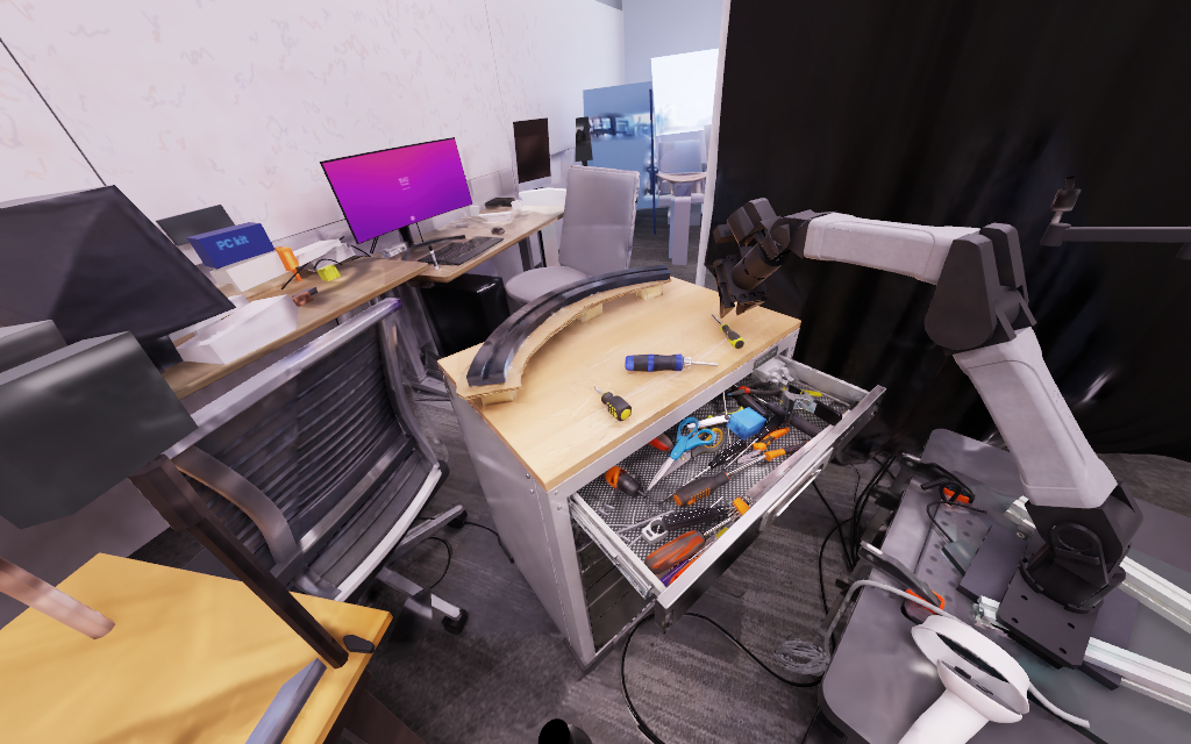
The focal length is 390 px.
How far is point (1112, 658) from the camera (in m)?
0.43
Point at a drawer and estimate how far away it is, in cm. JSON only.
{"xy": [770, 506], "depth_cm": 60.2}
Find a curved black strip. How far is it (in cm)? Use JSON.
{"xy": [496, 360], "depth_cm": 73.1}
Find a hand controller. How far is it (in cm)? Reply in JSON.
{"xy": [941, 725], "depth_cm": 40.1}
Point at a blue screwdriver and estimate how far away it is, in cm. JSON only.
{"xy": [653, 360], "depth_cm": 76.9}
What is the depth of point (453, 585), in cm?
135.5
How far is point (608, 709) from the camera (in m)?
1.05
